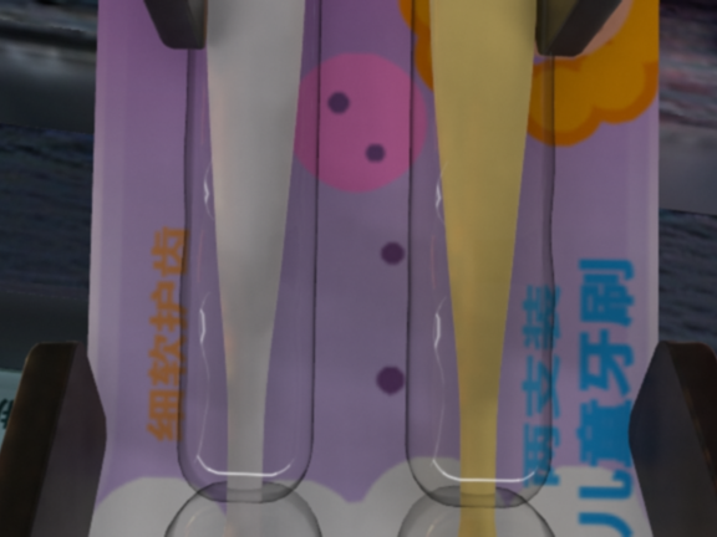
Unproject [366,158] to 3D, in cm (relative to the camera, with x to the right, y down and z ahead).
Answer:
(0.1, -1.7, 14.2)

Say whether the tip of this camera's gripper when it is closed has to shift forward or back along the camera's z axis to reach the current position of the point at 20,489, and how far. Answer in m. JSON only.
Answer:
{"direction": "back", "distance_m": 0.031}

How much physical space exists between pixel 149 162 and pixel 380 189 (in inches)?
1.40

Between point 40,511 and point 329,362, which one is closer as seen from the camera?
point 40,511

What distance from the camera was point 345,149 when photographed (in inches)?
5.59

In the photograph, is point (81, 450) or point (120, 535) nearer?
point (81, 450)

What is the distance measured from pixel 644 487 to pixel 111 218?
0.086m

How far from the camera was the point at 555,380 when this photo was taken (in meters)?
0.141

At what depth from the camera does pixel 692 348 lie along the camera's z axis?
0.381 ft

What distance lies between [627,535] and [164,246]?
8.2 centimetres

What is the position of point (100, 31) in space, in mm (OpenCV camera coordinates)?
(-40, -37, 142)

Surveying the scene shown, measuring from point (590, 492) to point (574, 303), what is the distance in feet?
0.093

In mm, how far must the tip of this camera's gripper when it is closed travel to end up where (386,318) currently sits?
10

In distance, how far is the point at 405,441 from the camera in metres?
0.140

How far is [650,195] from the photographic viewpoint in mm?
142

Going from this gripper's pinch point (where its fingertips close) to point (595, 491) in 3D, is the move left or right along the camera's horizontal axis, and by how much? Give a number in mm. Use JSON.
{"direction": "right", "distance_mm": 34}

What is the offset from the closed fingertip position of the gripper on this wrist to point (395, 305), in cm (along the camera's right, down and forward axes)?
(0.4, -0.4, 1.0)

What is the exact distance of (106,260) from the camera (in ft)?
0.462

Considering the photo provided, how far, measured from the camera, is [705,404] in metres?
0.110

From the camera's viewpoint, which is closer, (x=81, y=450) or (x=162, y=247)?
(x=81, y=450)

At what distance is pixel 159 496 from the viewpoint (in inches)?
5.48

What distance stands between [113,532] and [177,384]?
0.079ft

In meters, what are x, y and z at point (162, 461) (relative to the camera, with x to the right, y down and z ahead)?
(-0.030, 0.029, 0.139)

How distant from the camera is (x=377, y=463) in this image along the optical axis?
14.0cm
